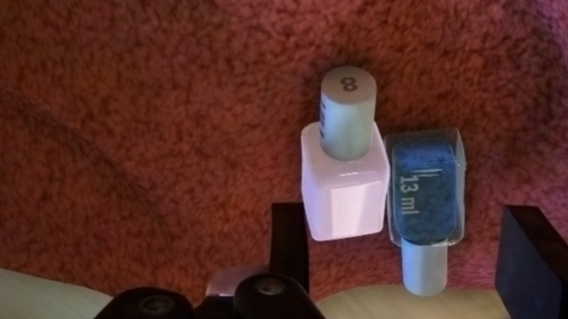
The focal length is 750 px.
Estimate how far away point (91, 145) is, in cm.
25.9
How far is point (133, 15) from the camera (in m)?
0.215
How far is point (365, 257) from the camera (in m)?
0.319
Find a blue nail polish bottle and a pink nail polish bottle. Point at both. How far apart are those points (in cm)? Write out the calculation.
Blue nail polish bottle: at (418, 221), depth ≈ 27.0 cm
Pink nail polish bottle: at (346, 210), depth ≈ 26.1 cm
Difference across the image ≈ 2.8 cm
Depth difference = 27.0 - 26.1 = 0.9 cm
Distance = √(difference across the image² + depth difference²) = √(2.8² + 0.9²) = 2.9 cm
